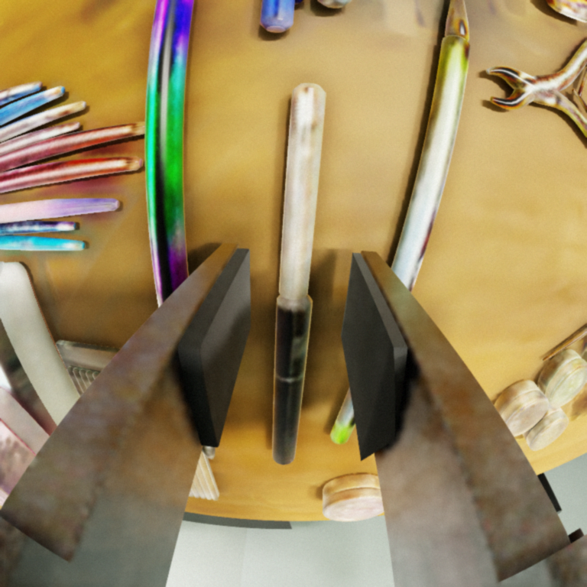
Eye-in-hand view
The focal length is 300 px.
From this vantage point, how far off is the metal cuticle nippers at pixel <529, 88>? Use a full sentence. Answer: Relative to the camera, the metal cuticle nippers at pixel <529, 88> sit at a depth of 5.6 centimetres.
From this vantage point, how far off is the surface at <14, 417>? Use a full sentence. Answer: Relative to the camera, the surface at <14, 417> sits at a depth of 7.6 centimetres.
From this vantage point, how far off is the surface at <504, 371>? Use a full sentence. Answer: Relative to the camera, the surface at <504, 371> sits at a depth of 11.1 centimetres.
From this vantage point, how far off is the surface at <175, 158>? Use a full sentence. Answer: Relative to the camera, the surface at <175, 158> sits at a depth of 6.7 centimetres.
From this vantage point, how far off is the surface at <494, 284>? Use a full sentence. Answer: Relative to the camera, the surface at <494, 284> sits at a depth of 9.2 centimetres.
